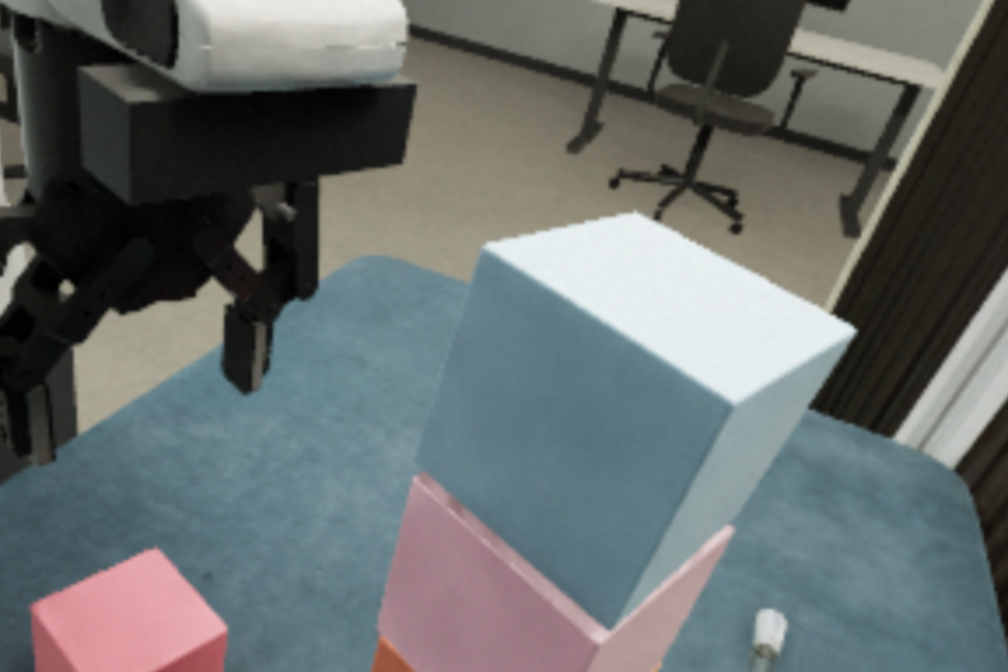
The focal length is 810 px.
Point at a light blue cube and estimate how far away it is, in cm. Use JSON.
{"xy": [614, 481], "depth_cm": 18.1}
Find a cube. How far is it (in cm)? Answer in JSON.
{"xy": [127, 624], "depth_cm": 40.9}
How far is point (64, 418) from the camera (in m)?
0.781
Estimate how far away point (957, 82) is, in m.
1.094
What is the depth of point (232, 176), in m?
0.210
